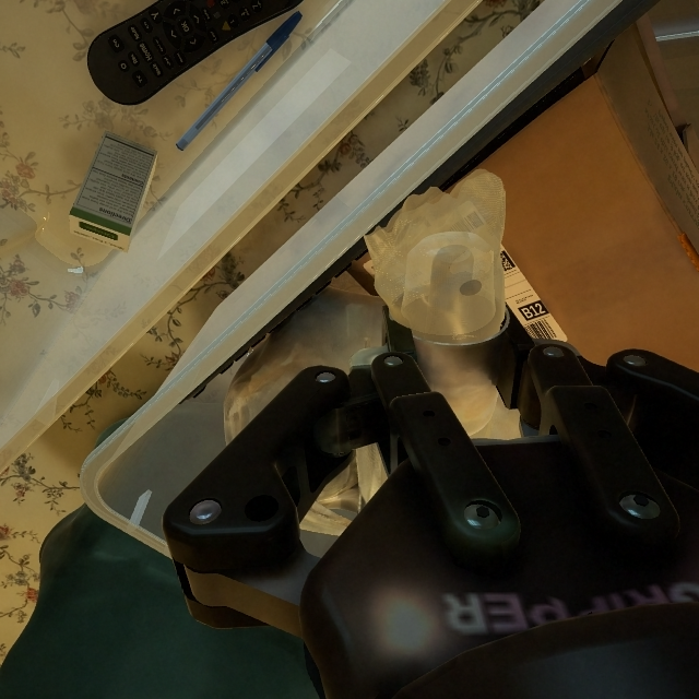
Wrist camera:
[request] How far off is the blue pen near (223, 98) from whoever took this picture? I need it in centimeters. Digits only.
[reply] 41.9
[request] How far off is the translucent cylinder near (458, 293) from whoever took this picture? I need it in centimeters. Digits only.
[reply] 13.9
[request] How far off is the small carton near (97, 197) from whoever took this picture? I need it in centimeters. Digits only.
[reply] 38.7
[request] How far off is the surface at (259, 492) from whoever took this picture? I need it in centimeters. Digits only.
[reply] 8.9
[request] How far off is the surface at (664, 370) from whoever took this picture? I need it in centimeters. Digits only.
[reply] 11.8
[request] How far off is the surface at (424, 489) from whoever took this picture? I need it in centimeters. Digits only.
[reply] 8.8
